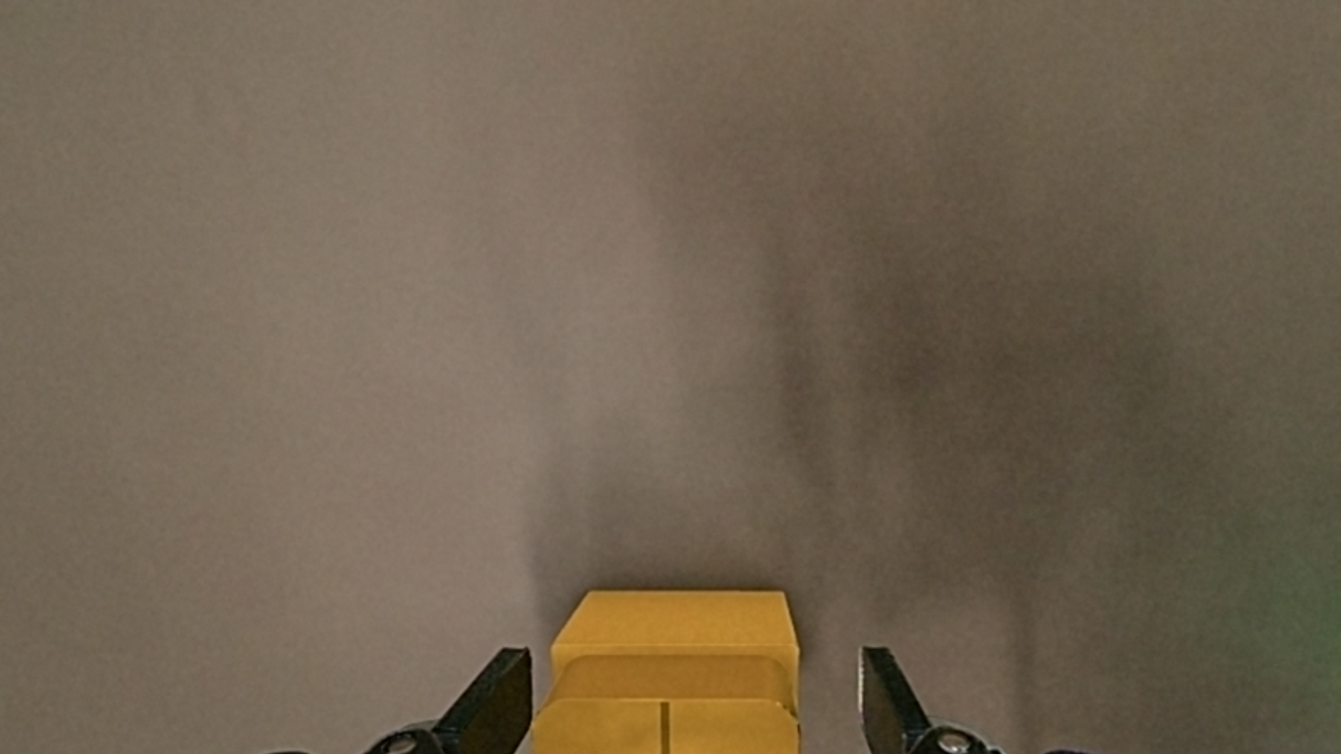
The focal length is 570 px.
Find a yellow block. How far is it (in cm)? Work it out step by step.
Location: (661, 670)
Edges: (544, 701), (797, 701)
Size in pixels = 797 - 544 = 253 px
Physical size ≈ 5.6 cm
Depth = focal length · physical size / size in pixels = 570 · 5.6 / 253 = 12.6 cm
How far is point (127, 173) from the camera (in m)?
0.163
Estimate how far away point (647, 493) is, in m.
0.175
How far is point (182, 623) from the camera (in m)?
0.182
